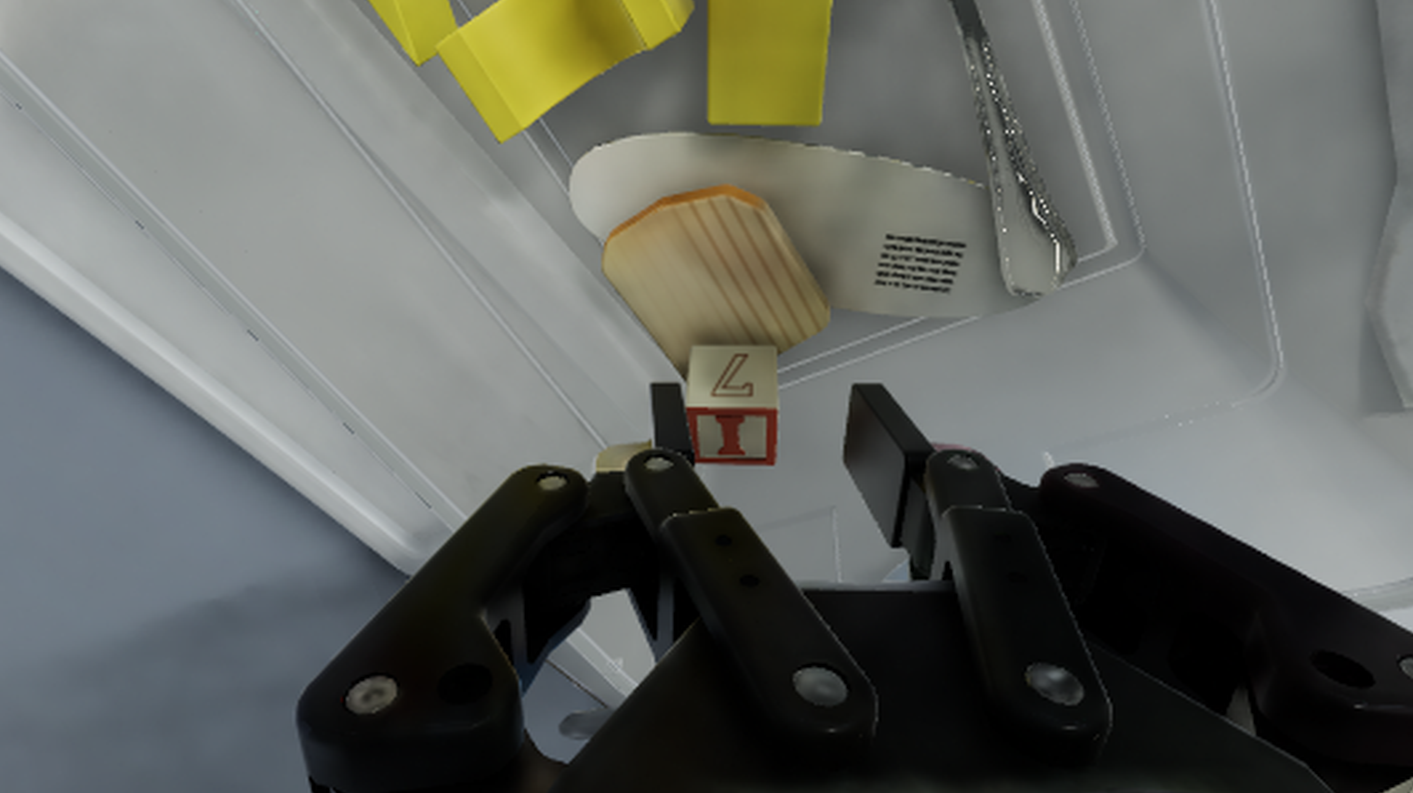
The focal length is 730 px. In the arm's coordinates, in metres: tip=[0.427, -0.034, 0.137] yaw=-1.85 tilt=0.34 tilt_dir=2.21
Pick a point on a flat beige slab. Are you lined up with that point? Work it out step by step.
Flat beige slab: pixel (919, 238)
Going straight down, the gripper lands at: (778, 269)
Offset right in the picture: about 0.042 m
Offset up in the picture: about 0.012 m
Picture right, in the arm's axes = (cos(yaw), sin(yaw)) = (cos(-1.85), sin(-1.85)) = (-0.276, -0.961)
Picture up, in the arm's axes = (-sin(yaw), cos(yaw)) = (0.961, -0.276)
Move = offset right * picture right + offset up * picture up = 0.042 * (-0.276, -0.961) + 0.012 * (0.961, -0.276) = (0.000, -0.044) m
Goal = tip + move = (0.427, -0.034) + (0.000, -0.044) = (0.427, -0.078) m
Length of the move = sqrt(0.000^2 + (-0.044)^2) = 0.044 m
Lined up (within 0.02 m)? 0.044 >= 0.02, so no
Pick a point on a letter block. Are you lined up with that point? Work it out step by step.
Letter block: pixel (746, 397)
Going straight down, the gripper lands at: (778, 269)
Offset right in the picture: about -0.004 m
Offset up in the picture: about -0.034 m
Picture right, in the arm's axes = (cos(yaw), sin(yaw)) = (cos(-1.85), sin(-1.85)) = (-0.276, -0.961)
Picture up, in the arm's axes = (-sin(yaw), cos(yaw)) = (0.961, -0.276)
Move = offset right * picture right + offset up * picture up = -0.004 * (-0.276, -0.961) + (-0.034) * (0.961, -0.276) = (-0.032, 0.013) m
Goal = tip + move = (0.427, -0.034) + (-0.032, 0.013) = (0.395, -0.021) m
Length of the move = sqrt((-0.032)^2 + 0.013^2) = 0.035 m
Lined up (within 0.02 m)? 0.035 >= 0.02, so no
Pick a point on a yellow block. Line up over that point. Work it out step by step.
Yellow block: pixel (514, 41)
Going straight down, the gripper lands at: (778, 269)
Offset right in the picture: about -0.079 m
Offset up in the picture: about 0.064 m
Picture right, in the arm's axes = (cos(yaw), sin(yaw)) = (cos(-1.85), sin(-1.85)) = (-0.276, -0.961)
Picture up, in the arm's axes = (-sin(yaw), cos(yaw)) = (0.961, -0.276)
Move = offset right * picture right + offset up * picture up = -0.079 * (-0.276, -0.961) + 0.064 * (0.961, -0.276) = (0.083, 0.058) m
Goal = tip + move = (0.427, -0.034) + (0.083, 0.058) = (0.510, 0.024) m
Length of the move = sqrt(0.083^2 + 0.058^2) = 0.101 m
Already lined up (within 0.02 m)? 0.101 >= 0.02, so no
